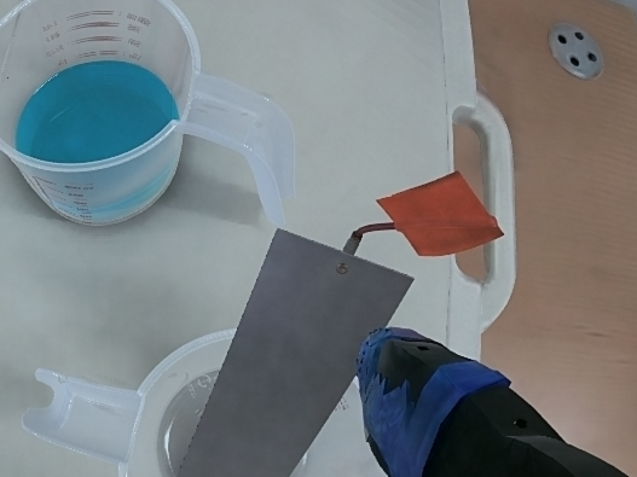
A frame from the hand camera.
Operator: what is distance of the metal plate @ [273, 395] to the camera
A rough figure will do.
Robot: About 9 in
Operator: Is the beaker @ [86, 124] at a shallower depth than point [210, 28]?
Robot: Yes
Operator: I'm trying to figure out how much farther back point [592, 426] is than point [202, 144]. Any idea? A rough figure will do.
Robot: About 10 in
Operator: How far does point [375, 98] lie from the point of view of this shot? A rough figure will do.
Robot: About 13 in
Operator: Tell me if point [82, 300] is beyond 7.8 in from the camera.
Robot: Yes
